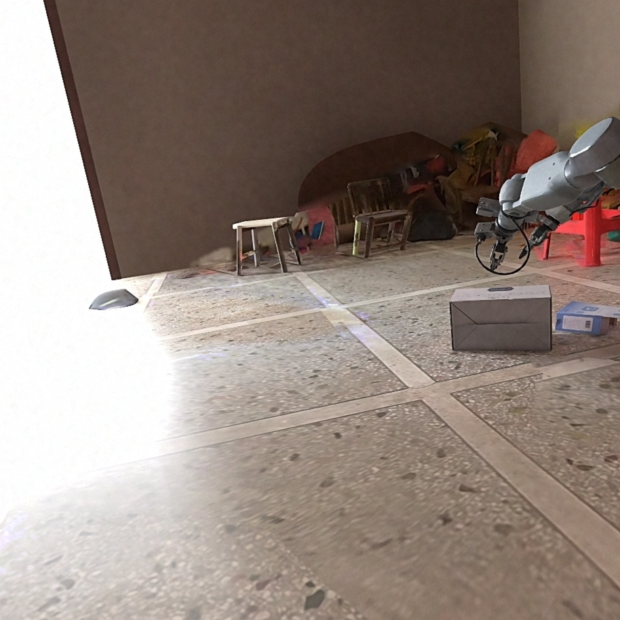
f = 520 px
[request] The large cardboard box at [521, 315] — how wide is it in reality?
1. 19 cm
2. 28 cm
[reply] 2
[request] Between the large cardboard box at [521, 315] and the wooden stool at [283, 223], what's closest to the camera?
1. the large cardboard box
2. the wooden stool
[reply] 1
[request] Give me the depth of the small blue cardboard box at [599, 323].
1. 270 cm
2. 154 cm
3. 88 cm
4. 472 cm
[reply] 2
